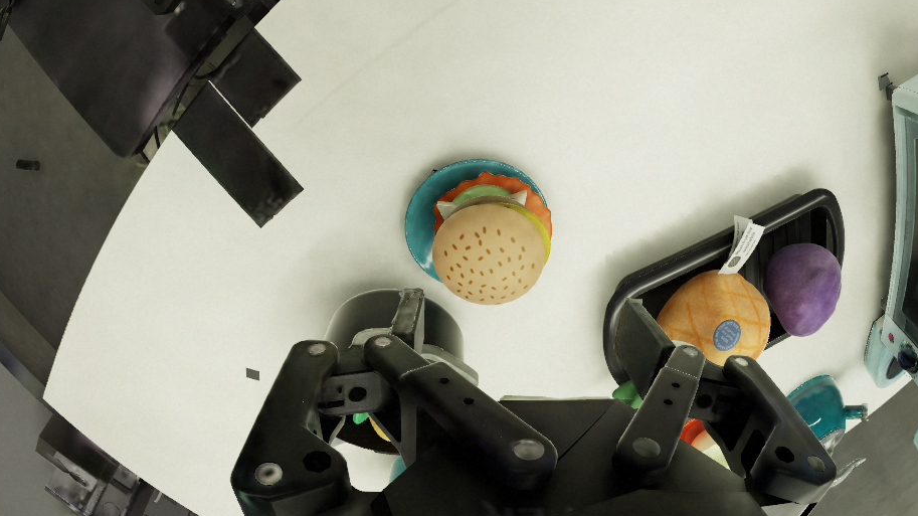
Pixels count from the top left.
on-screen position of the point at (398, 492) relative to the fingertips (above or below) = below
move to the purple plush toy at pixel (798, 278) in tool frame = right: 23.9 cm, down: 1.0 cm, forward: 7.9 cm
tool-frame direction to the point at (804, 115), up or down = up
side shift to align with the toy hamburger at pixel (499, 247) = left: 0.5 cm
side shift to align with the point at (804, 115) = right: 24.9 cm
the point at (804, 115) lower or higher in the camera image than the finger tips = higher
